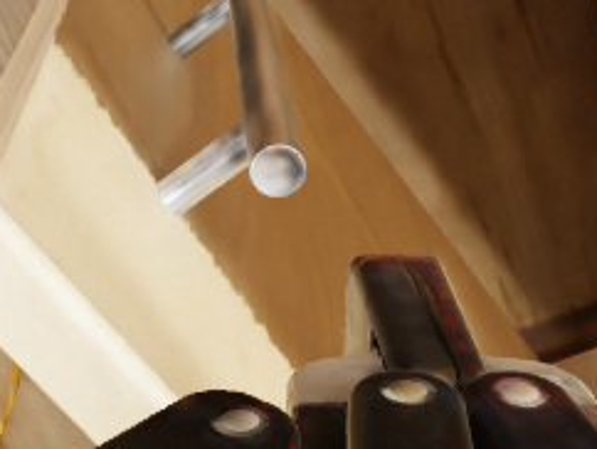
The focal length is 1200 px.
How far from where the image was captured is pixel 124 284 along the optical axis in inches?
8.71

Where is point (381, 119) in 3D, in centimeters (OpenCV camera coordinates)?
(6.2, -7.8, 92.3)

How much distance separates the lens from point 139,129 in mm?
300

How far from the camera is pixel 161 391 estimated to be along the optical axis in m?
0.21

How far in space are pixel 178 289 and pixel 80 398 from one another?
0.05m

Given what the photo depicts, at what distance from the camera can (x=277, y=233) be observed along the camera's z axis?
0.37 m

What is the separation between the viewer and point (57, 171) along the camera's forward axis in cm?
22.8

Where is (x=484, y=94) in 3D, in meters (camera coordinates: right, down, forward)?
(0.138, -0.096, 0.922)

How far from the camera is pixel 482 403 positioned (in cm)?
12.5

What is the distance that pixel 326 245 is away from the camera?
1.400ft

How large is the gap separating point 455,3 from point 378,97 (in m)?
0.09

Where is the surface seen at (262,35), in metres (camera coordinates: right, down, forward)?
(-0.010, -0.051, 0.329)

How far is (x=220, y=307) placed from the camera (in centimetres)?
26.7

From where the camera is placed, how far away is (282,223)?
1.257 ft

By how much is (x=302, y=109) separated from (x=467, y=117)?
358 mm

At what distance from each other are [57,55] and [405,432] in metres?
0.18
